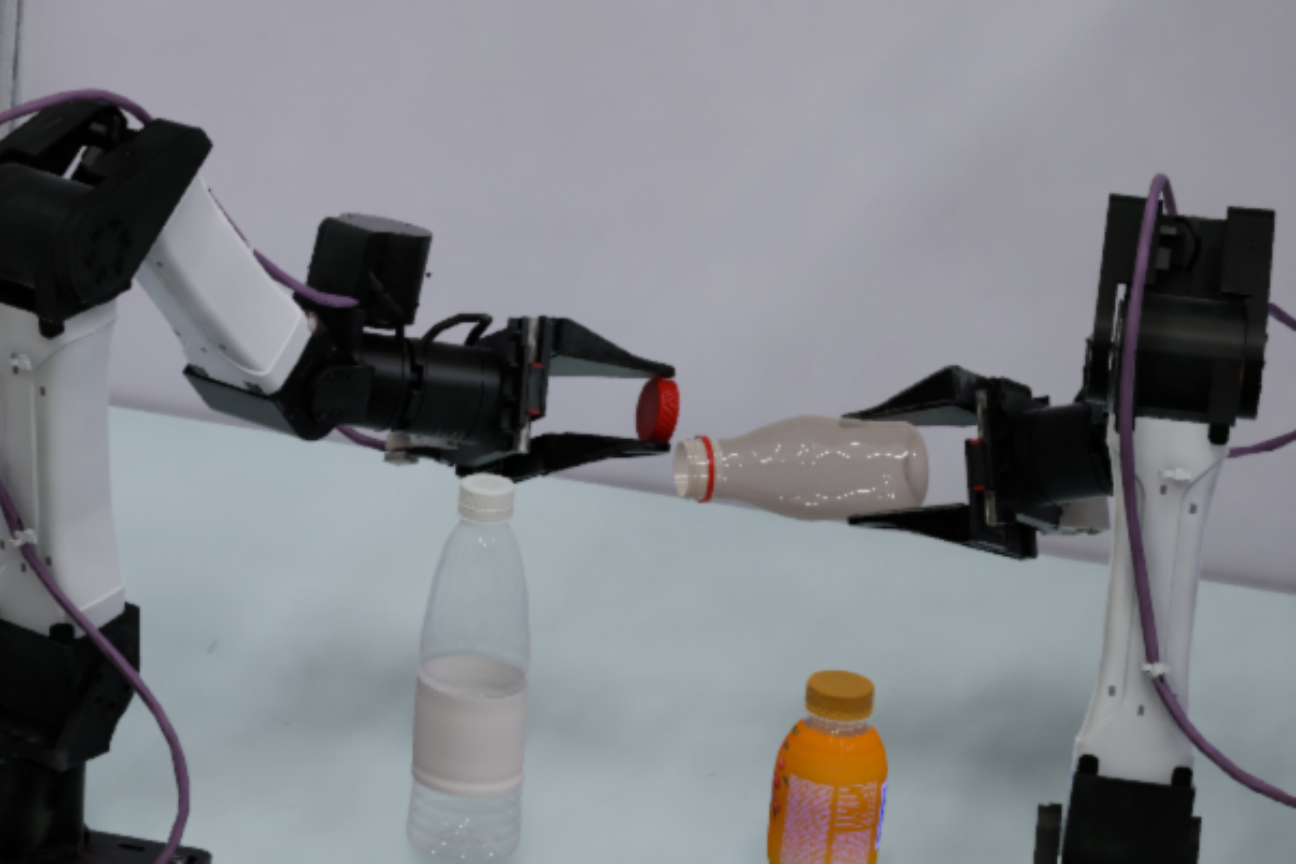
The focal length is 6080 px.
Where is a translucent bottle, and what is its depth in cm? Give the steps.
Pixel: (852, 463)
Opposite edges: (672, 468), (928, 468)
Size in pixels = 928 - 672 = 256 px
True size: about 15.2 cm
Distance = focal length * true size / size in pixels = 6080 * 15.2 / 256 = 361.0 cm
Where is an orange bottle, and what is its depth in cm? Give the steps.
Pixel: (839, 826)
Opposite edges: (771, 781), (885, 788)
Size in pixels = sqrt((885 - 771)^2 + (788 - 781)^2) = 114 px
True size: about 6.6 cm
Distance = focal length * true size / size in pixels = 6080 * 6.6 / 114 = 352.0 cm
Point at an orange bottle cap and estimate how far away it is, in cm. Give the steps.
Pixel: (841, 701)
Opposite edges: (805, 693), (874, 693)
Size in pixels = 874 - 805 = 69 px
True size: about 3.9 cm
Distance = focal length * true size / size in pixels = 6080 * 3.9 / 69 = 343.7 cm
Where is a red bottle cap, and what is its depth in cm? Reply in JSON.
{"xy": [658, 398], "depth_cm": 358.0}
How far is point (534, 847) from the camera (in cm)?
354.2
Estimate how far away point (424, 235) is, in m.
3.544
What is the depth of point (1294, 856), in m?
3.611
